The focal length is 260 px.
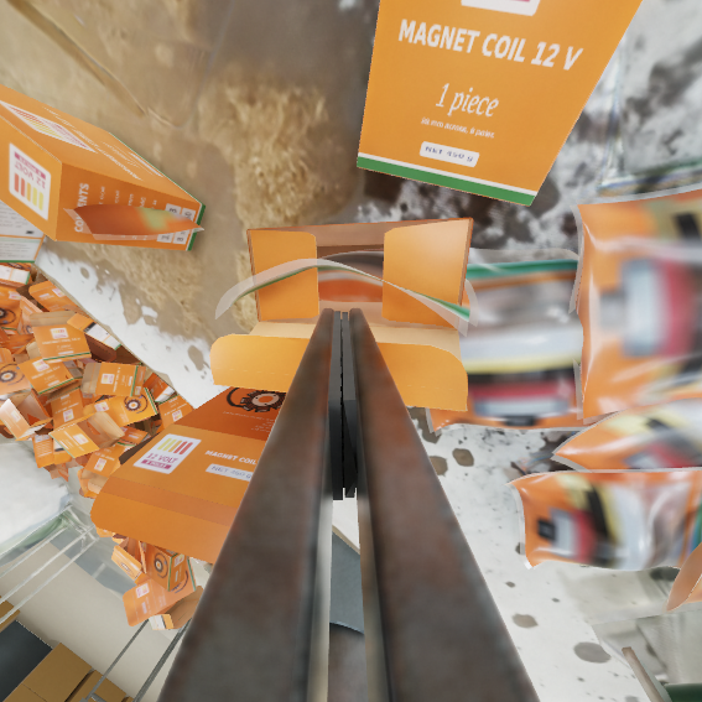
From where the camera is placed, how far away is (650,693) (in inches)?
5.74

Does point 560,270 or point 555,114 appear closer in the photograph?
point 555,114

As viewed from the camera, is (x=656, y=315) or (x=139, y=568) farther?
(x=139, y=568)

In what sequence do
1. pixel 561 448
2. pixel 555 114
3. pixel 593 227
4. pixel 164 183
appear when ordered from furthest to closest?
1. pixel 164 183
2. pixel 561 448
3. pixel 593 227
4. pixel 555 114

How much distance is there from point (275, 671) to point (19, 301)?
145.2cm

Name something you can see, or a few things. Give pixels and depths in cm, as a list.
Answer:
- plastic packet (693, 422): 16.5 cm
- orange box (42, 159): 14.7 cm

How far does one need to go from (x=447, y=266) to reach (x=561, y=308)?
0.350 feet

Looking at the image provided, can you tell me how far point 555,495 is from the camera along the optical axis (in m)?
0.209

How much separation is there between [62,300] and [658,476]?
144.8 centimetres

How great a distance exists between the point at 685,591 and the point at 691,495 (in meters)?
0.070

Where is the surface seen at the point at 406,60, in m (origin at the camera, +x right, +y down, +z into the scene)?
(0.027, -0.140, 0.136)

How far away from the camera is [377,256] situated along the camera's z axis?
0.157 meters

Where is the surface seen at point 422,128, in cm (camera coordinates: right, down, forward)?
(3.8, -11.8, 14.8)

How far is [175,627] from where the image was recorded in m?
0.716

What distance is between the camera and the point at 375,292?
0.510 feet

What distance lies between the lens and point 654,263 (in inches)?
6.00

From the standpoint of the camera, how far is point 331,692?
26.8 cm

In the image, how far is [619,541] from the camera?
196 millimetres
